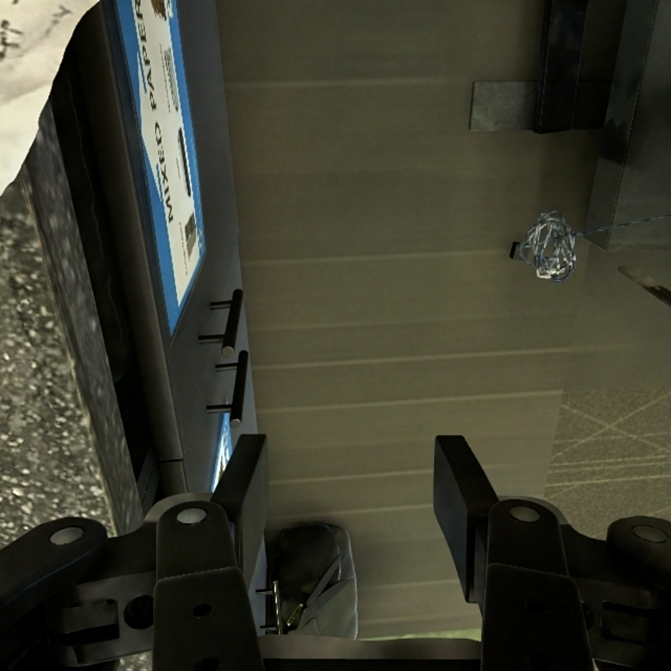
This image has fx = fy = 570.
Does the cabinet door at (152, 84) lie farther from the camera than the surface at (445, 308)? no
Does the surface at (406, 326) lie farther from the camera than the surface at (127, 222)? yes
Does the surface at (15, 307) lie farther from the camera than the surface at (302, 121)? no
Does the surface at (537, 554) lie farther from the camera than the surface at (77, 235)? no
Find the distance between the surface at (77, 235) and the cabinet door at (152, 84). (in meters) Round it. 0.24 m
